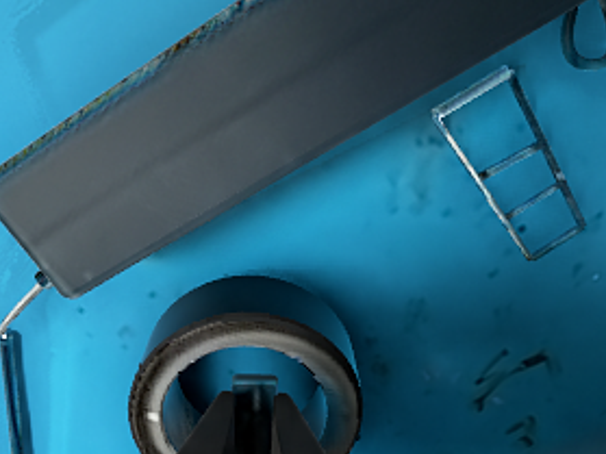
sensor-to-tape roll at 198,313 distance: 10.9 centimeters.
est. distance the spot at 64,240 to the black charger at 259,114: 3.7 centimeters.
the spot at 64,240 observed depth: 8.4 centimeters.
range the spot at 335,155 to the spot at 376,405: 6.5 centimeters.
